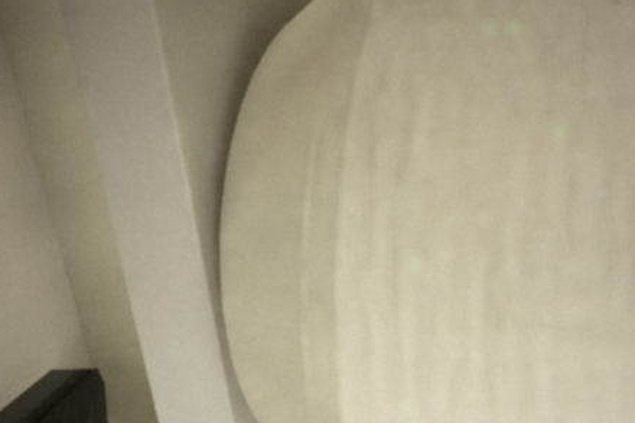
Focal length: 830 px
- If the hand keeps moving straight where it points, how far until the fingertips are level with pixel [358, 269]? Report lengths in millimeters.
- 8 mm in the pointing direction.
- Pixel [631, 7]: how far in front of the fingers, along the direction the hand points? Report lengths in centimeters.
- 1.2 cm more.
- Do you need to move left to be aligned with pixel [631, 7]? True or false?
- false
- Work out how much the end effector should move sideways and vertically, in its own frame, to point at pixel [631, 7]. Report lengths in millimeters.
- It's 28 mm to the right and 55 mm up.
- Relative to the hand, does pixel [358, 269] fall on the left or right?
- From what I can see, left.
